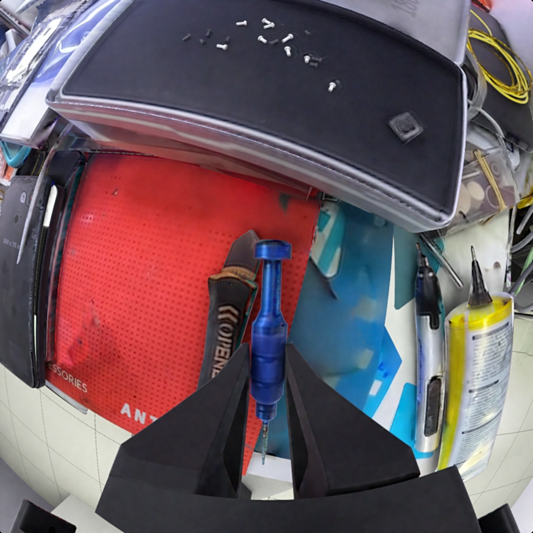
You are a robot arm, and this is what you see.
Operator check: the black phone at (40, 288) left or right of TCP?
left
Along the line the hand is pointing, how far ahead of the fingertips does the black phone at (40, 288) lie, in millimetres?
28
